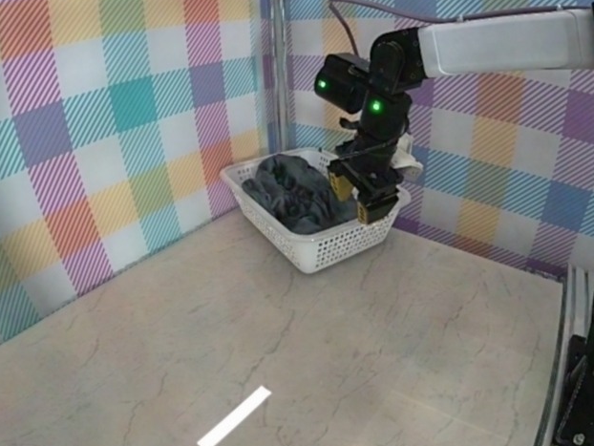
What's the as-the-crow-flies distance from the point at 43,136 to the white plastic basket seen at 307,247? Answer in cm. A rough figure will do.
Approximately 46 cm.
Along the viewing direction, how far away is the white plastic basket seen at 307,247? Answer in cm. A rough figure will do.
55 cm, roughly.
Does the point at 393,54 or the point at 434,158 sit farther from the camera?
Probably the point at 434,158.
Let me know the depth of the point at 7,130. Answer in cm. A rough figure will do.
Around 39 cm.
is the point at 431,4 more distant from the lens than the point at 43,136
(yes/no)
Yes
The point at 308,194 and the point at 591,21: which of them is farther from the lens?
The more distant is the point at 308,194.
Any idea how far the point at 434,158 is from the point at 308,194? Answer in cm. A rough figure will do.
Roughly 28 cm.
